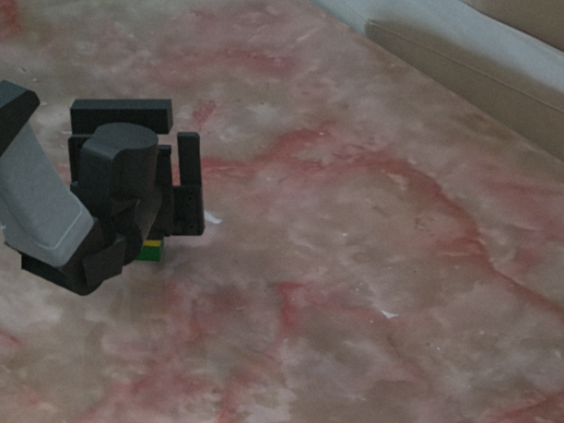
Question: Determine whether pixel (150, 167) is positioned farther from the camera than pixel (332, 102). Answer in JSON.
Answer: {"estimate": false}

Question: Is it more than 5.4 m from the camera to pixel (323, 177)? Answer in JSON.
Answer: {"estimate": false}

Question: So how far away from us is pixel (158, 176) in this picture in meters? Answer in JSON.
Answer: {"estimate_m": 2.12}

